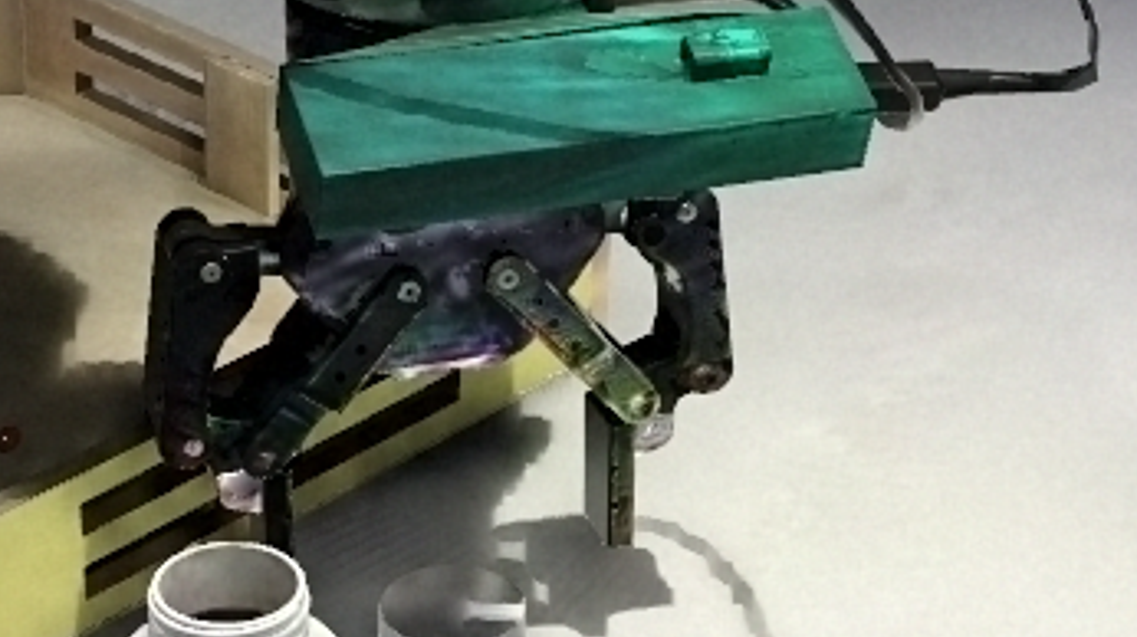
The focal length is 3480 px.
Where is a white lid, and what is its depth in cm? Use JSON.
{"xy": [458, 635], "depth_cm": 92.4}
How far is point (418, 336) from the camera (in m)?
0.88
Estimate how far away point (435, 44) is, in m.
0.79
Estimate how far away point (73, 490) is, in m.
0.91
